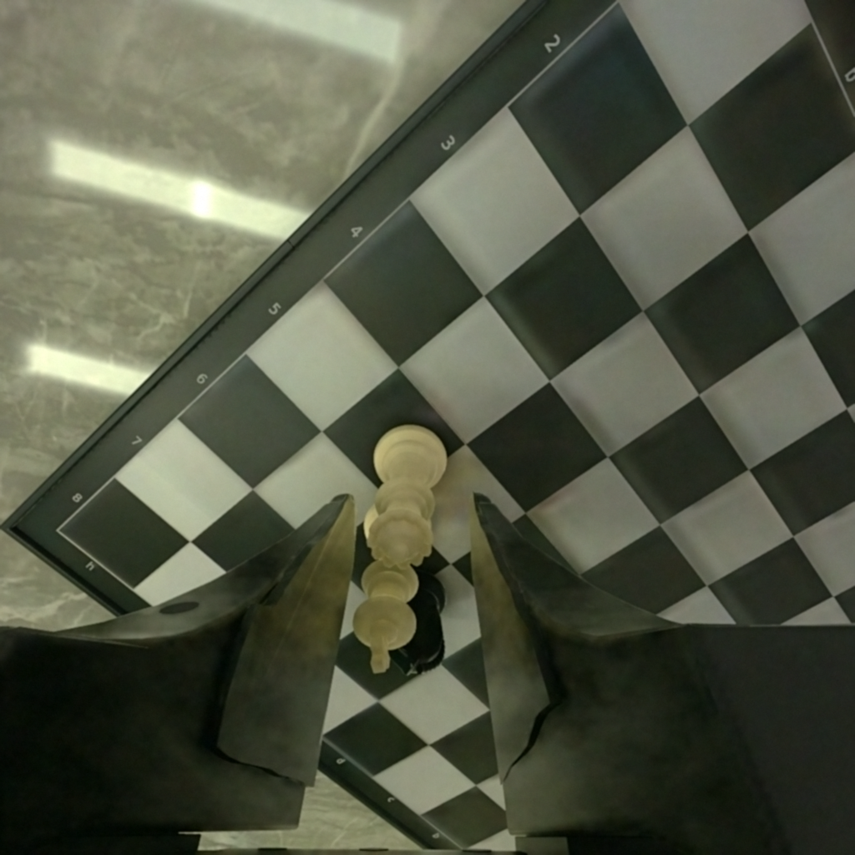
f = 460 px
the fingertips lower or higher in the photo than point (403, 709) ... higher
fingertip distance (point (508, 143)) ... 4 in
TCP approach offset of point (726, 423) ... 1 in
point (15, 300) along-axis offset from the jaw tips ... 3 in
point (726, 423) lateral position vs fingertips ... 4 in to the right
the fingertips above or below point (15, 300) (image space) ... below
